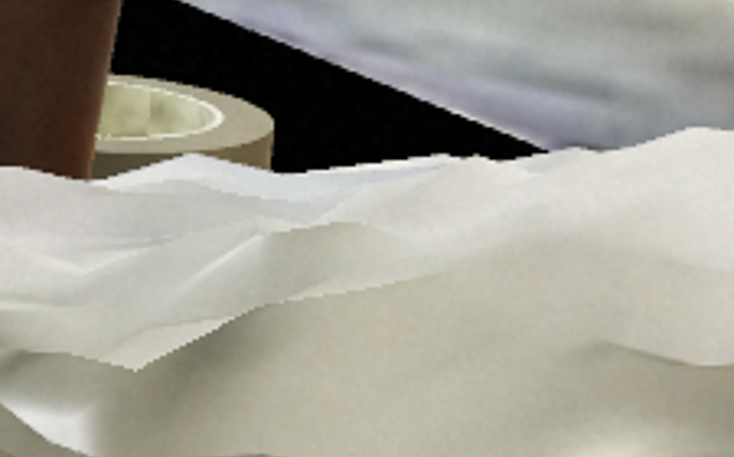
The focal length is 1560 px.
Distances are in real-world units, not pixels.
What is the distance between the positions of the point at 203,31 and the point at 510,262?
77.9 cm

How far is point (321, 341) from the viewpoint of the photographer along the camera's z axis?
0.127m

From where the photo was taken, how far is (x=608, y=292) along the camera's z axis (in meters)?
0.144

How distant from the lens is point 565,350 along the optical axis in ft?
0.435

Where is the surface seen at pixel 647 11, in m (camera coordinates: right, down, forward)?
(0.052, -0.040, 0.293)

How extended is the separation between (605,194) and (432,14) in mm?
118

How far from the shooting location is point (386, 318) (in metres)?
0.132

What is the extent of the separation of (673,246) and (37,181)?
0.292 ft

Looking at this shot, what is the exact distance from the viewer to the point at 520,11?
0.966 ft

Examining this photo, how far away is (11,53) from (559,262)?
0.195 m

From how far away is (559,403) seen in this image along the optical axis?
0.120 m

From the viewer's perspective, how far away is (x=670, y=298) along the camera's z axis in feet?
0.476

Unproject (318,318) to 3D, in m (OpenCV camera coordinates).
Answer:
(-0.004, 0.007, 0.130)

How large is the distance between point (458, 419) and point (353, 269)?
41 millimetres

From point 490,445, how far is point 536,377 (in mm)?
10

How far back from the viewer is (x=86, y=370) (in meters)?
0.121

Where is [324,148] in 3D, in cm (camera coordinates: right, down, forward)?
(-2.5, -4.8, 94.1)

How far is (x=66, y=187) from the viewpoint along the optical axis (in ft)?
0.684
